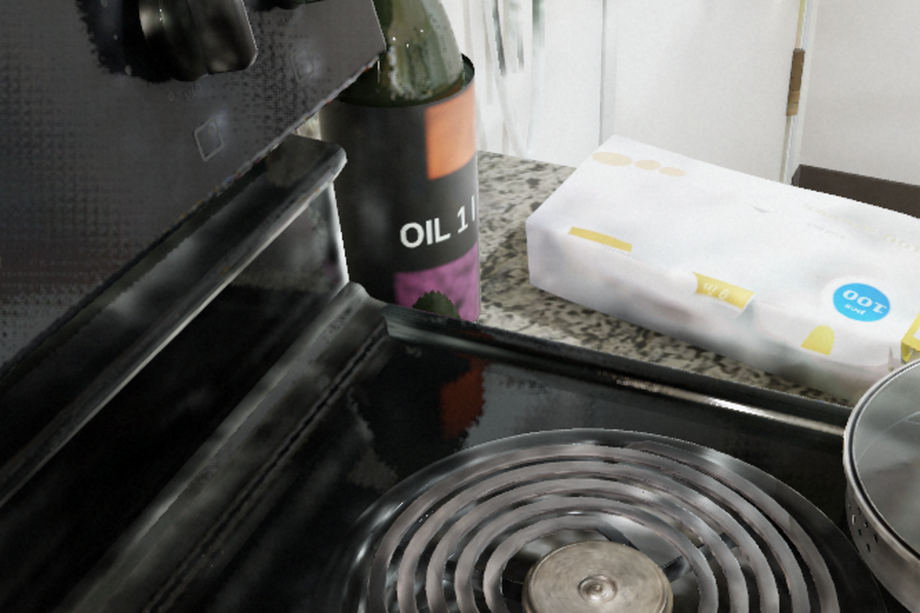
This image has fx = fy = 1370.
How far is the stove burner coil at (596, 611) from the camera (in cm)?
54.6
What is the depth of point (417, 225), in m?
0.736
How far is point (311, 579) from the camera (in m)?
0.584
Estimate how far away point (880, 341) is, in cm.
72.8
